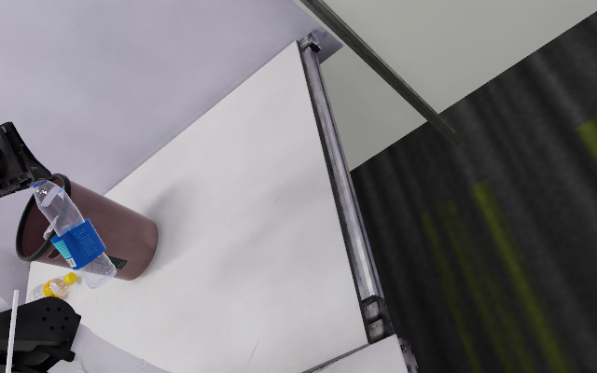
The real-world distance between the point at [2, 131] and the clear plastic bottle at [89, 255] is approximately 25cm.
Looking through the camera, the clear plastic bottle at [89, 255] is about 94cm away.
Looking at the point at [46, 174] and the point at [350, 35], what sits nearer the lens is the point at [46, 174].
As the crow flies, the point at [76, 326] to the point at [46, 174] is 33cm.
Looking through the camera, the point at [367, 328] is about 83cm away.
